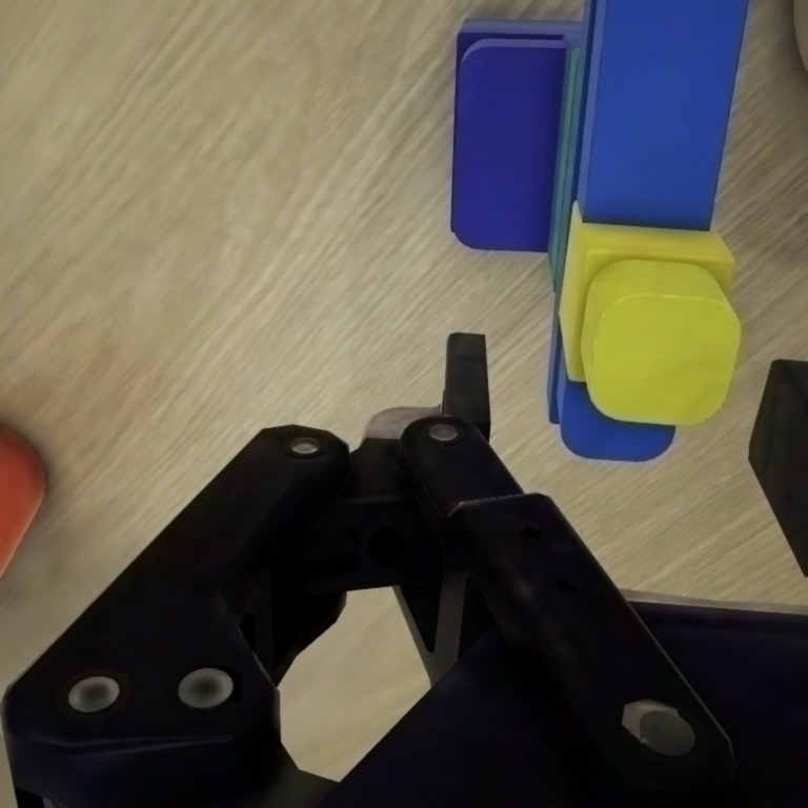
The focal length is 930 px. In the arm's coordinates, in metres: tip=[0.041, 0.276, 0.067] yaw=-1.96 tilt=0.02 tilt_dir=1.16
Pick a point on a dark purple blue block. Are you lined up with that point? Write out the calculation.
Dark purple blue block: pixel (496, 174)
Where the gripper would land: (613, 362)
Gap right in the image ≈ -0.024 m
Gap up in the image ≈ 0.008 m
Image right, in the arm's axes = (cos(yaw), sin(yaw)) = (cos(-1.96), sin(-1.96)) = (-0.379, -0.925)
Image up, in the arm's axes = (-sin(yaw), cos(yaw)) = (0.925, -0.379)
Move = gap right × image right + gap up × image up = -0.024 × (-0.379, -0.925) + 0.008 × (0.925, -0.379) = (0.016, 0.019) m
New position = tip + move = (0.041, 0.276) + (0.016, 0.019) = (0.057, 0.295) m
Distance to move = √(0.016² + 0.019²) = 0.025 m
Lined up (within 0.02 m)? 0.025 ≥ 0.02, so no
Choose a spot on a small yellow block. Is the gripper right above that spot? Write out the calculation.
Small yellow block: pixel (667, 339)
Where the gripper would land: (613, 362)
Gap right in the image ≈ 0.009 m
Gap up in the image ≈ 0.006 m
Image right, in the arm's axes = (cos(yaw), sin(yaw)) = (cos(-1.96), sin(-1.96)) = (-0.379, -0.925)
Image up, in the arm's axes = (-sin(yaw), cos(yaw)) = (0.925, -0.379)
Move = gap right × image right + gap up × image up = 0.009 × (-0.379, -0.925) + 0.006 × (0.925, -0.379) = (0.002, -0.011) m
New position = tip + move = (0.041, 0.276) + (0.002, -0.011) = (0.043, 0.265) m
Distance to move = √(0.002² + (-0.011)²) = 0.011 m
Lined up (within 0.02 m)? 0.011 < 0.02, so yes
